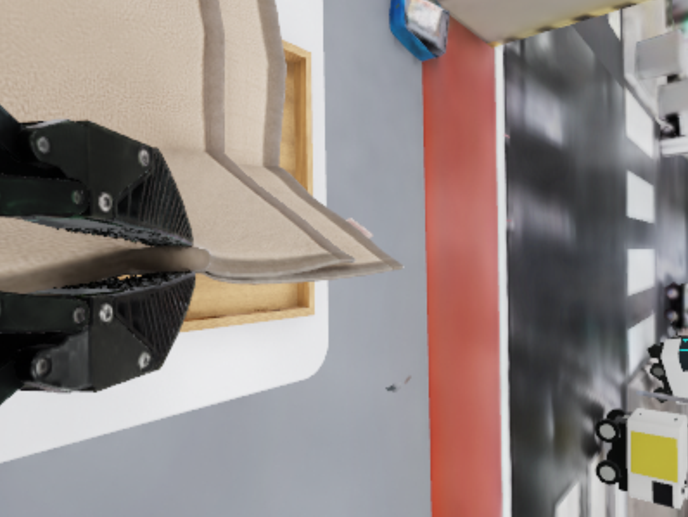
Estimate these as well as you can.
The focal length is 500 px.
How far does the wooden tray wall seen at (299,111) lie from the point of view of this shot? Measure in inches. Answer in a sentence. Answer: The distance from the camera to the wooden tray wall seen at (299,111) is 19.5 in.
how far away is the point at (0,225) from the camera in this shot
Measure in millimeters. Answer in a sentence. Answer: Along the camera's viewing axis, the point at (0,225) is 205 mm out.
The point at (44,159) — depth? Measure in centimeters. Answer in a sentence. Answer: From where the picture was taken, the point at (44,159) is about 11.2 cm away.
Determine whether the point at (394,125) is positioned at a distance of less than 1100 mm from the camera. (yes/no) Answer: No.
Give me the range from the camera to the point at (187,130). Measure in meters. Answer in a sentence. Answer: The estimated depth of the point at (187,130) from the camera is 0.376 m.
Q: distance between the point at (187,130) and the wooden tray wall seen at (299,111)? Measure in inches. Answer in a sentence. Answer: The direct distance between the point at (187,130) and the wooden tray wall seen at (299,111) works out to 5.8 in.
